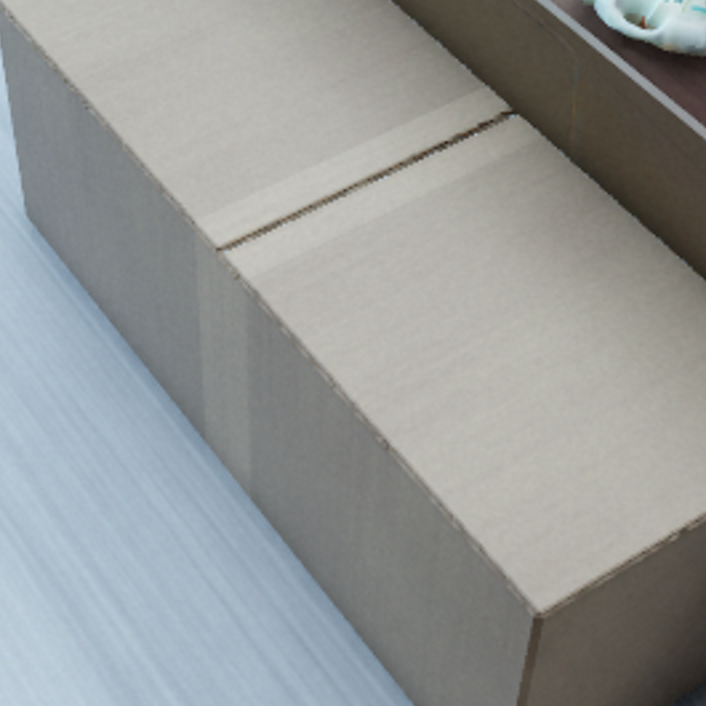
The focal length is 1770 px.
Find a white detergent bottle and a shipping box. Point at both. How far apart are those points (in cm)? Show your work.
White detergent bottle: pixel (691, 9), depth: about 105.5 cm
Shipping box: pixel (584, 542), depth: about 74.9 cm
Offset in the image plane: about 29.9 cm
Depth offset = 105.5 - 74.9 = 30.6 cm
Straight-line distance = sqrt(offset in the image plane^2 + depth offset^2) = sqrt(29.9^2 + 30.6^2) = 42.8 cm
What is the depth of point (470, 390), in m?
0.805
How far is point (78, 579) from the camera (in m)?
0.957
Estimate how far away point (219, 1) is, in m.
0.997
